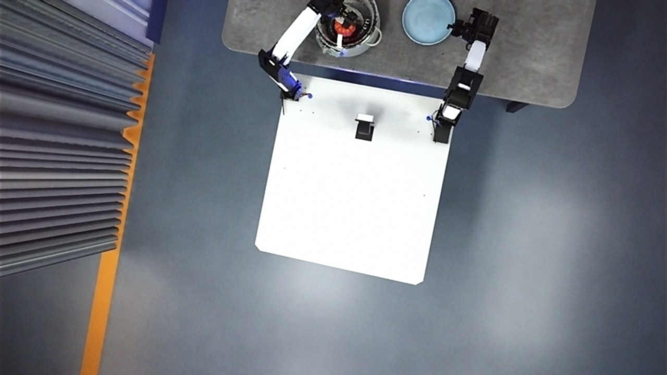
Is the green steamer at (x=340, y=53) less than 0.87 metres from the camera? -> no
Tell me if pixel (x=461, y=8) is nearer to the camera than 4.9 metres. -> yes
Give me the depth of pixel (x=515, y=169). -> 2.75 metres
Pixel (x=374, y=129) is it farther from camera than pixel (x=613, y=89)? -> no
depth from camera for pixel (x=612, y=121) -> 2.69 metres
